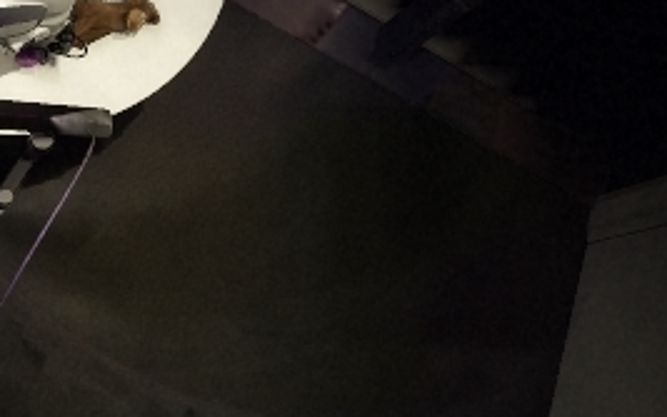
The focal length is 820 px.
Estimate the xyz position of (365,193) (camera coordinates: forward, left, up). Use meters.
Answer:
(2.663, -0.096, 0.048)

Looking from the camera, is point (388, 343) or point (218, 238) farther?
point (388, 343)

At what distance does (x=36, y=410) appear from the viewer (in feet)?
6.678

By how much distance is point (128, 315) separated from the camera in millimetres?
2206

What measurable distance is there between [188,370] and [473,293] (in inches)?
39.63

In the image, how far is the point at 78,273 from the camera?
7.101 feet

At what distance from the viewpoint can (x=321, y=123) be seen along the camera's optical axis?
8.670 feet

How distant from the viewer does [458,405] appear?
2647 millimetres

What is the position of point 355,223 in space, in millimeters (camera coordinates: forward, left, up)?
(2620, -63, -47)

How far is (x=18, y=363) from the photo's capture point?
2039 millimetres

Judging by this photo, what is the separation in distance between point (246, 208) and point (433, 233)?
65.8cm

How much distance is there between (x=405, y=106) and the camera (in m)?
2.818

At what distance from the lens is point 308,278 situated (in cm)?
249.7

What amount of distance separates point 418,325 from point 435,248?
10.44 inches

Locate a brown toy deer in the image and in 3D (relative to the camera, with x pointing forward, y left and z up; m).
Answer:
(101, 11), at (1.500, 0.437, 0.372)

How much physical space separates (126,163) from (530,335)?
1.451 m
